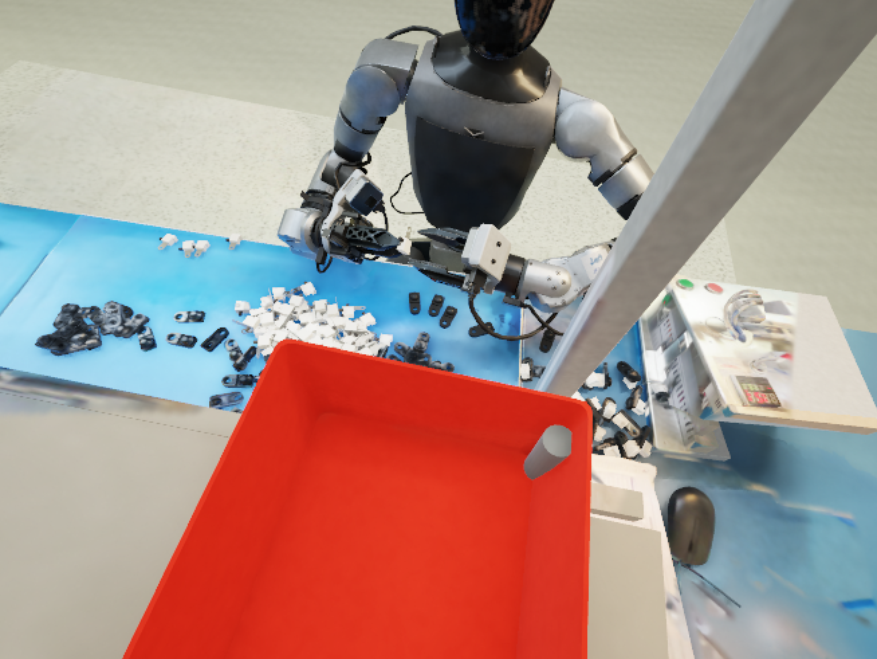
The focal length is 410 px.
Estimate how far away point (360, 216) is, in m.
0.55
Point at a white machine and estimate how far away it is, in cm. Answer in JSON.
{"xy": [689, 355], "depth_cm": 56.4}
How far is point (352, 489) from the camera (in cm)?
33.7
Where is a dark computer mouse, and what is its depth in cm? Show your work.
Location: (699, 528)
Edges: (691, 487), (691, 564)
Size in pixels = 564 − 487 = 77 px
Real size ≈ 9.6 cm
Distance = focal length × real size ÷ size in pixels = 410 × 9.6 ÷ 77 = 51.1 cm
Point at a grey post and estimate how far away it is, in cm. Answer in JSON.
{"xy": [771, 81], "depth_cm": 17.8}
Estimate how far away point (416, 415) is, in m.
0.34
